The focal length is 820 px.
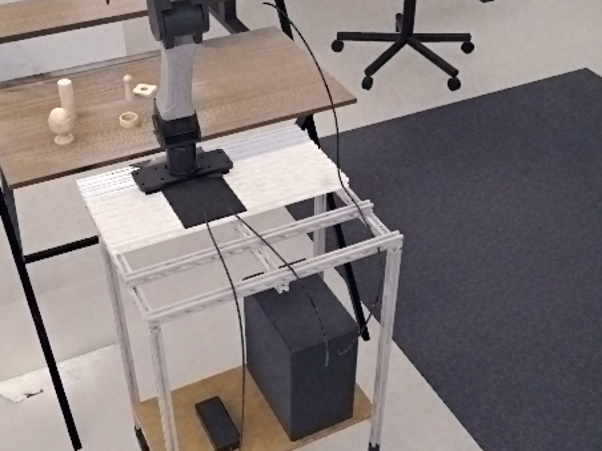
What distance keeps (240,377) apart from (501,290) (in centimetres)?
91.5

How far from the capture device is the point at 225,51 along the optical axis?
2.115 m

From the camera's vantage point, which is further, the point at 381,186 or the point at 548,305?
the point at 381,186

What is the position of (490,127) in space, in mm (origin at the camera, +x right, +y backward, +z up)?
(746, -3203, 387)

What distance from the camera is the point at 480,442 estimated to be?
2.017 meters

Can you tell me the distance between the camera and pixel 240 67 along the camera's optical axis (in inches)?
80.57

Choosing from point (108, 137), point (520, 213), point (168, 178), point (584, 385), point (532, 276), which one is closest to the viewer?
point (168, 178)

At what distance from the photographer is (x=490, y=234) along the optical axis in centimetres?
267.0

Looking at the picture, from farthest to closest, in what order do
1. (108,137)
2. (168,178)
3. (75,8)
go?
(75,8), (108,137), (168,178)

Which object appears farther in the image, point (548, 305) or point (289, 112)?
point (548, 305)

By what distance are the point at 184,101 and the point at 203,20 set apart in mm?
200

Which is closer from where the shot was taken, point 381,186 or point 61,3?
point 61,3

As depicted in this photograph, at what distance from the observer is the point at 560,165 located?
2.994 meters

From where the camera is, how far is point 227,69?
2035mm

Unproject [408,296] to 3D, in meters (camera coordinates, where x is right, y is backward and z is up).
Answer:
(0.321, -2.436, -0.212)

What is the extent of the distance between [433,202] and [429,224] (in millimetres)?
123

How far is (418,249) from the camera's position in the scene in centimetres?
260.8

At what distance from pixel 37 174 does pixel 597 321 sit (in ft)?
5.254

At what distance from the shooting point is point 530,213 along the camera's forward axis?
108.77 inches

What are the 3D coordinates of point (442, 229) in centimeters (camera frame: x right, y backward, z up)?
(46.9, -269.0, -1.3)

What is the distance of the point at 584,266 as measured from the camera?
8.356 feet

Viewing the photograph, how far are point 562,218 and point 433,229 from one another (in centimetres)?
45.0

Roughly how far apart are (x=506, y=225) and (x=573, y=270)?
281 mm
